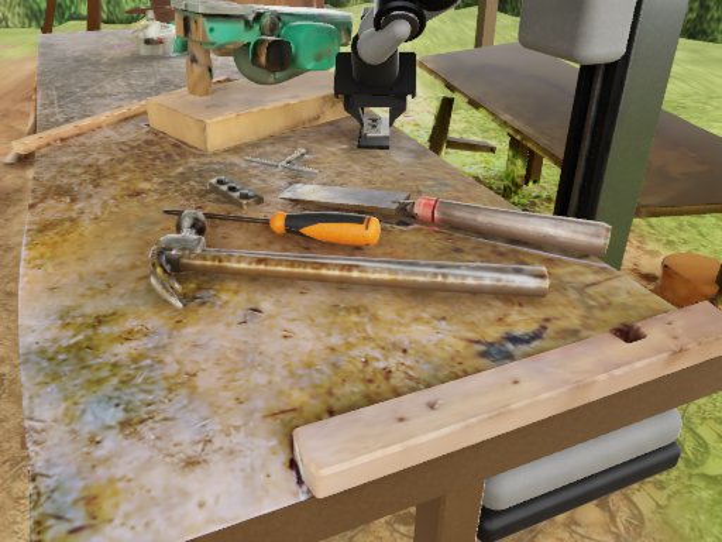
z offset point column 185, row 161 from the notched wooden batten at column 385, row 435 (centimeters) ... 43.6
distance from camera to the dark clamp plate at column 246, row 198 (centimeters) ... 66.9
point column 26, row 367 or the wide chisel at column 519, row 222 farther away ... wide chisel at column 519, row 222
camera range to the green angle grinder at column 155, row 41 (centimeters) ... 128.0
